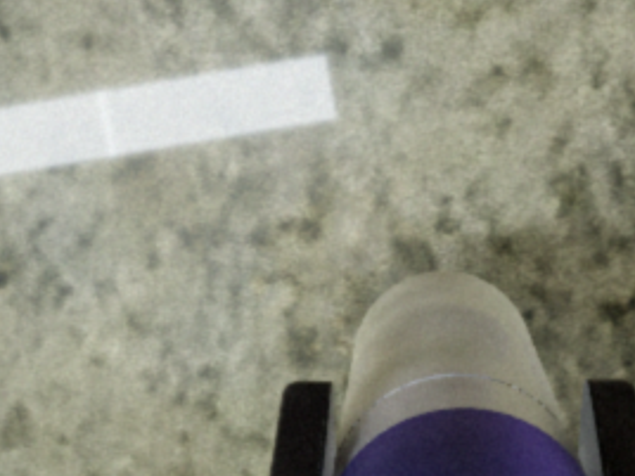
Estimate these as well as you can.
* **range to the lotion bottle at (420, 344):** 16.5 centimetres
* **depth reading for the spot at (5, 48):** 26.4 centimetres
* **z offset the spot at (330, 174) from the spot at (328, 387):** 11.7 centimetres
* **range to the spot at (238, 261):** 26.8 centimetres
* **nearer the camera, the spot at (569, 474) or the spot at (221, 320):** the spot at (569, 474)
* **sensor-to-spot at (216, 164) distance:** 26.5 centimetres
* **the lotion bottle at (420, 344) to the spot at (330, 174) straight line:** 10.4 centimetres
